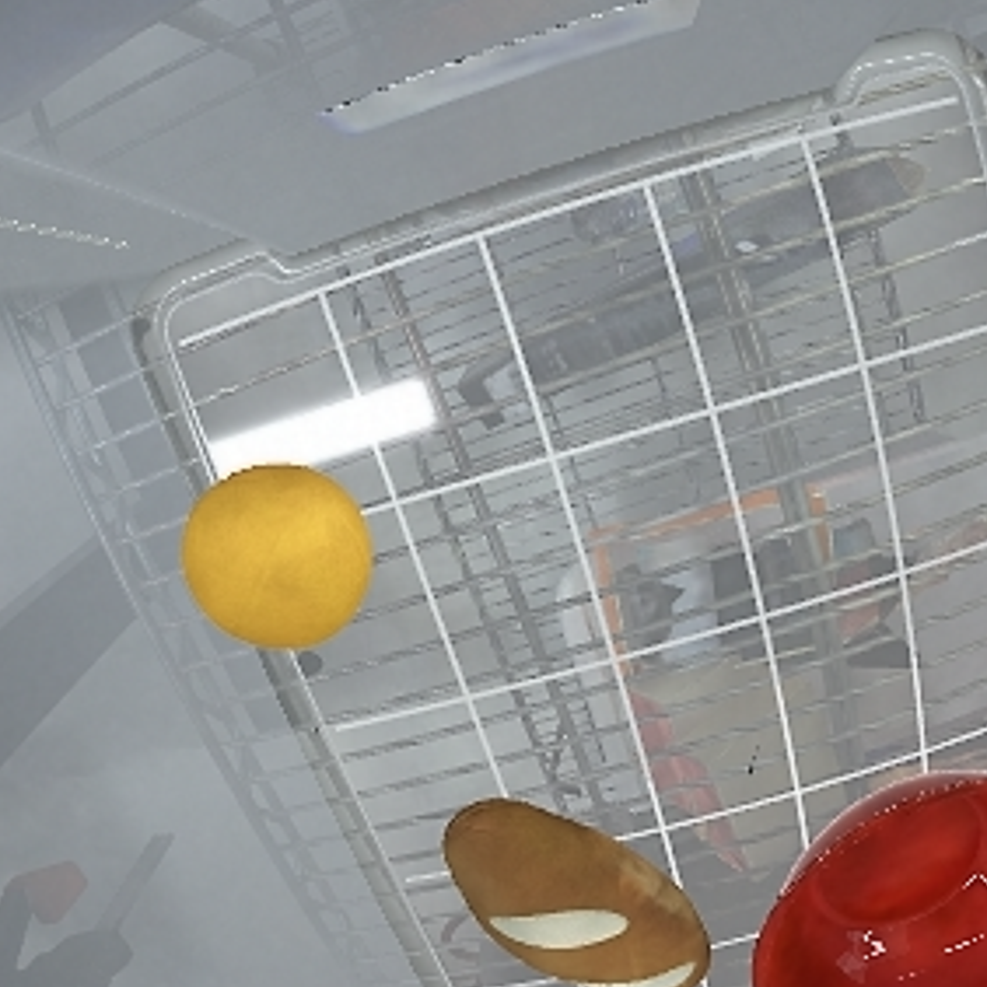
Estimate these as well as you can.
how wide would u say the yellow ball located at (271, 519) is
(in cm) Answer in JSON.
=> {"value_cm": 6.3}
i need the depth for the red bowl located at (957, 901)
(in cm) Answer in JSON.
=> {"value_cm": 35.2}
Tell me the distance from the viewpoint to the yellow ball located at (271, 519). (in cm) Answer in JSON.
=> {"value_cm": 27.8}
